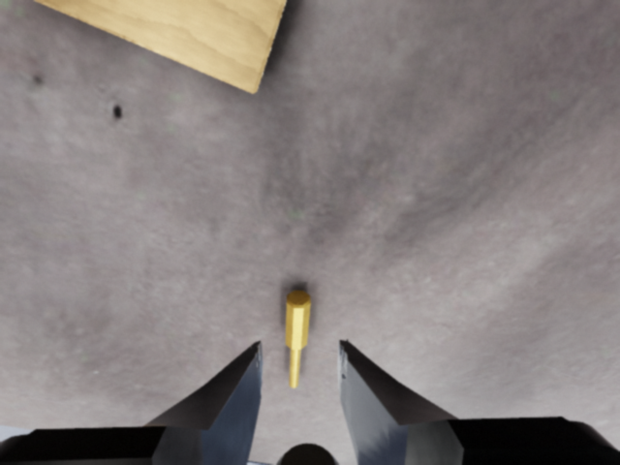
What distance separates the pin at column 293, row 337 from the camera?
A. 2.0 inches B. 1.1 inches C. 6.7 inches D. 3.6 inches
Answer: C
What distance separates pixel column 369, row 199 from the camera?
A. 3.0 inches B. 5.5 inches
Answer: B
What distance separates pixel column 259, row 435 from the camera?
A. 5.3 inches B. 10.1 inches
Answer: B
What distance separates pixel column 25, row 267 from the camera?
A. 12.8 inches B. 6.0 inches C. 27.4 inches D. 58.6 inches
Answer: B
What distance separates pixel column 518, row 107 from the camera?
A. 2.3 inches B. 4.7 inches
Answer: B
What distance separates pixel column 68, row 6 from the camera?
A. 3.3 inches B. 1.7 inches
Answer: A
